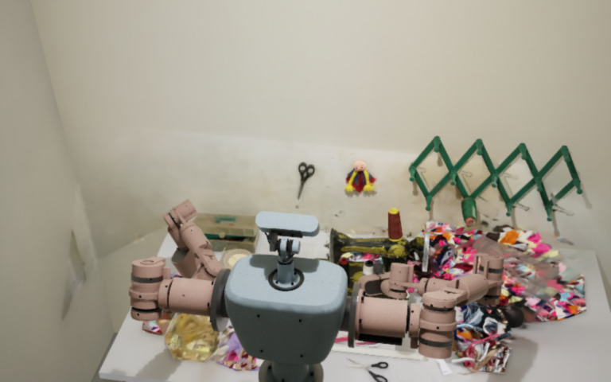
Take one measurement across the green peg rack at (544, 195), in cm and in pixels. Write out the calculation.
Actual size ≈ 64.9 cm
Edges: (409, 171), (580, 185)
Apparent size = √((580 - 409)² + (185 - 171)²) = 172 px
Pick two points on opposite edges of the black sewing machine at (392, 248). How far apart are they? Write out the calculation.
Actual size ≈ 37.1 cm
Edges: (327, 240), (430, 254)
Apparent size = √((430 - 327)² + (254 - 240)²) = 104 px
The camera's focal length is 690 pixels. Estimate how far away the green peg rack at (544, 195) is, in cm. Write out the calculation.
Distance from the camera = focal length · actual size / apparent size = 690 · 64.9 / 172 = 260.4 cm
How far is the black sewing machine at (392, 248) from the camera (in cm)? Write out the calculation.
Distance from the camera = focal length · actual size / apparent size = 690 · 37.1 / 104 = 246.1 cm
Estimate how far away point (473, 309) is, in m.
2.489
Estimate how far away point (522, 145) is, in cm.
258.4
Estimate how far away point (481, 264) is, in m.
2.007
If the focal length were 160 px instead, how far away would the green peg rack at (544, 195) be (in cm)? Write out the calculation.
Distance from the camera = focal length · actual size / apparent size = 160 · 64.9 / 172 = 60.4 cm
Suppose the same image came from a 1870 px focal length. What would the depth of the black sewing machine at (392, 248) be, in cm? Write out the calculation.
Distance from the camera = focal length · actual size / apparent size = 1870 · 37.1 / 104 = 667.1 cm
